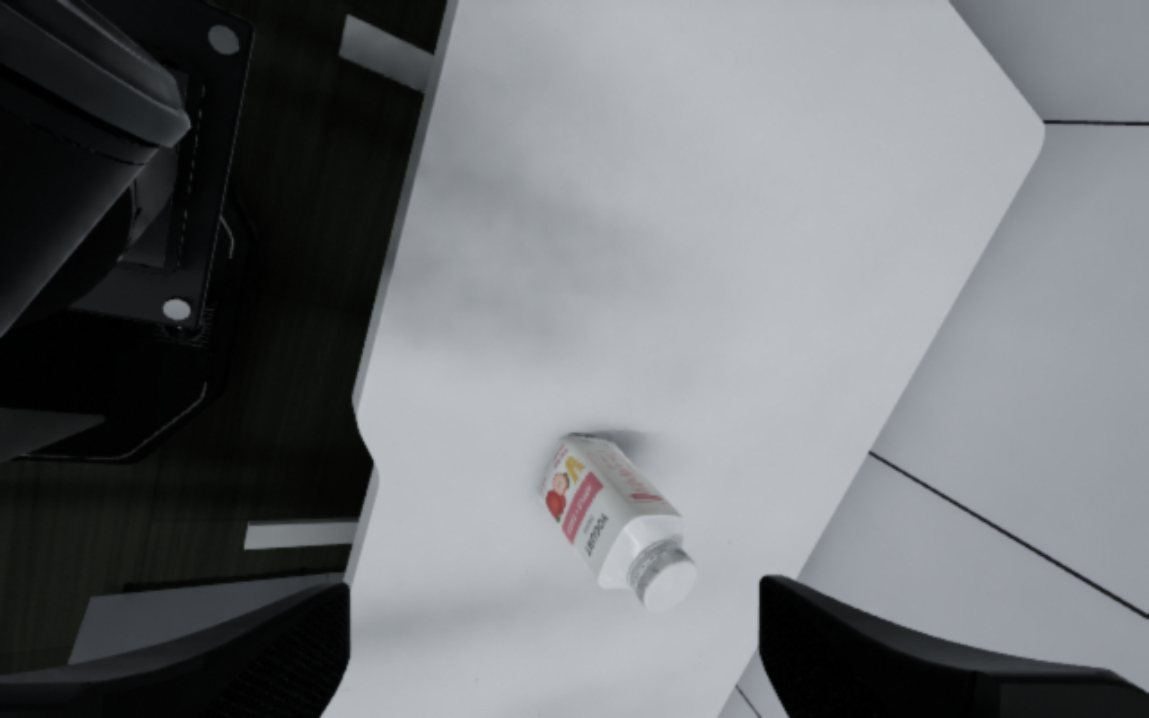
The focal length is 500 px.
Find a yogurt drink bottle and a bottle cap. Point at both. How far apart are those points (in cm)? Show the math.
Yogurt drink bottle: pixel (641, 523), depth ≈ 30.3 cm
Bottle cap: pixel (657, 584), depth ≈ 28.9 cm
Difference across the image ≈ 3.1 cm
Depth difference = 30.3 - 28.9 = 1.4 cm
Distance = √(difference across the image² + depth difference²) = √(3.1² + 1.4²) = 3.4 cm
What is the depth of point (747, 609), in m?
0.646
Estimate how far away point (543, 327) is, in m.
0.330
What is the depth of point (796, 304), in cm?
44.1
